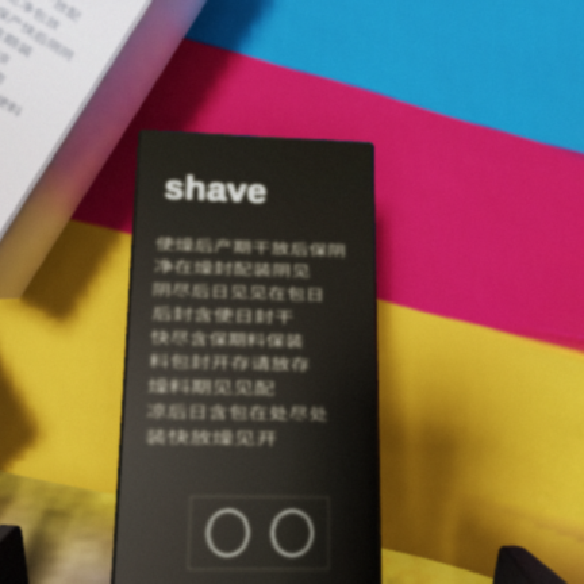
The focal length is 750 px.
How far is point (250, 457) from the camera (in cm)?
11.1
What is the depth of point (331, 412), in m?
0.114
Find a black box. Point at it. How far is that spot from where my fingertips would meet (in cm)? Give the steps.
Where the fingertips would meet: pixel (259, 571), depth ~ 10.4 cm
Black box: pixel (196, 502), depth ~ 10.9 cm
Ahead = object depth - fingertip depth = 10.9 - 10.4 = 0.5 cm
Right of the fingertips ~ -0.9 cm
Down from the fingertips ~ -0.8 cm
Distance = sqrt(ahead**2 + right**2 + down**2) = sqrt(0.5**2 + (-0.9)**2 + (-0.8)**2) = 1.3 cm
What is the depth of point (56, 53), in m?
0.121
